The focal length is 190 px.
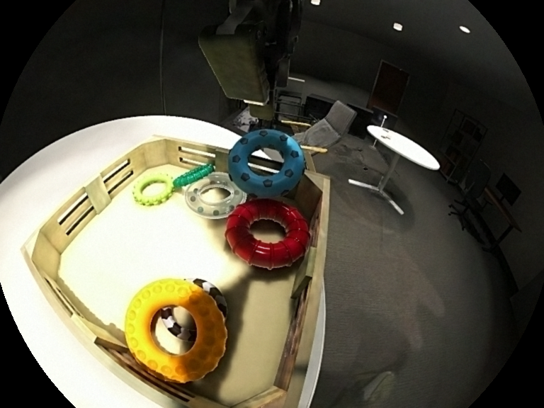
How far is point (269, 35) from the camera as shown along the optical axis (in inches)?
3.43

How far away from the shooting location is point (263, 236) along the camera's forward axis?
225 mm

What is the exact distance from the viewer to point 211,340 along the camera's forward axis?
11.0 cm

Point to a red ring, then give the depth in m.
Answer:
(247, 217), 0.213 m

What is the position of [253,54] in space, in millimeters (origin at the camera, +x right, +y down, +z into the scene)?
(-8, -66, 68)

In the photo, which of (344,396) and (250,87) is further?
(344,396)

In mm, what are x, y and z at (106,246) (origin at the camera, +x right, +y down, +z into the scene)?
(-194, 50, 167)

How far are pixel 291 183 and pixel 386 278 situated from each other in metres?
1.65

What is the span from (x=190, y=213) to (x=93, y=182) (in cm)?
14.5

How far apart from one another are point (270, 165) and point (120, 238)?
0.21 meters

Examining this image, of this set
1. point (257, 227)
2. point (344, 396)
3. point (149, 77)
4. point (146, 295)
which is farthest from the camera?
point (149, 77)

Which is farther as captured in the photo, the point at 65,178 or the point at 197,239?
the point at 65,178

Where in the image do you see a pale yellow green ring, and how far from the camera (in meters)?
(141, 185), 0.240 meters

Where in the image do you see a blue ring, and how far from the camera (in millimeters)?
(239, 166), 224 millimeters

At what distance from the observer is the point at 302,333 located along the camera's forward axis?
0.345ft

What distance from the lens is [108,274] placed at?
0.477 feet

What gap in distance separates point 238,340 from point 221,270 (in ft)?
0.24

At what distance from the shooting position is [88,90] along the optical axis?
0.65 meters

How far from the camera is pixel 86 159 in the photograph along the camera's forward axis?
0.29m

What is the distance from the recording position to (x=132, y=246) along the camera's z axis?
0.18 meters
